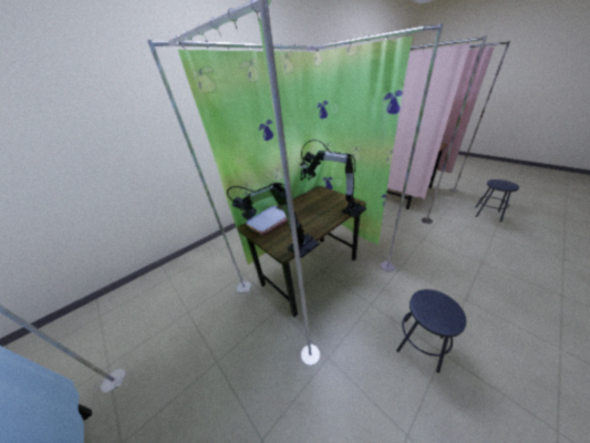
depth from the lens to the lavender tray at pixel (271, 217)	1.77 m
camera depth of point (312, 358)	1.55 m
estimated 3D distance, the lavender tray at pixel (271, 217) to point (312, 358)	1.13 m
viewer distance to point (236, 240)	2.85 m
